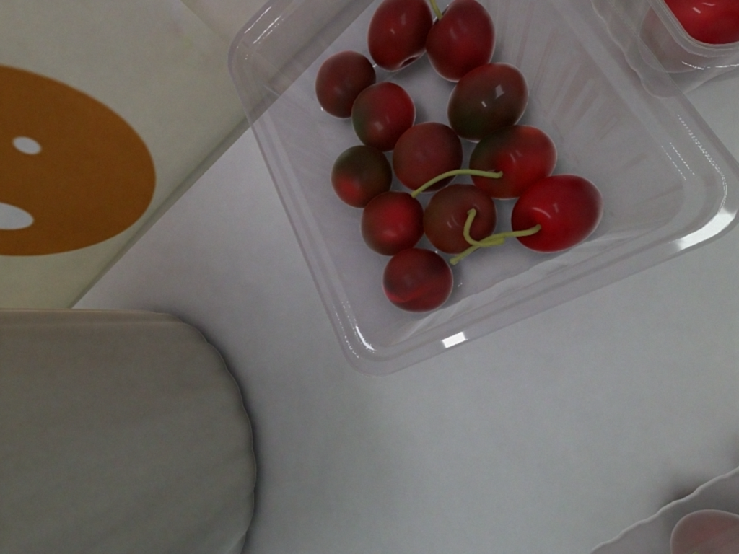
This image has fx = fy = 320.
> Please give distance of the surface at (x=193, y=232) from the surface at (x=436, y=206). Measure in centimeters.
About 18.3 cm.
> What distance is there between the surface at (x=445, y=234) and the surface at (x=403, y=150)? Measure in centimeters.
About 4.1 cm.
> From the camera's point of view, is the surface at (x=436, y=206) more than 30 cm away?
No.
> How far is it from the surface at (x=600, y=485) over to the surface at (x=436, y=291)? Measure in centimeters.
About 10.2 cm.
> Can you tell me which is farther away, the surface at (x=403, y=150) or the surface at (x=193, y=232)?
The surface at (x=193, y=232).
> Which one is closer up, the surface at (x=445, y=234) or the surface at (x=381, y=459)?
The surface at (x=445, y=234).
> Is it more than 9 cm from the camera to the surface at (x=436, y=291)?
Yes.
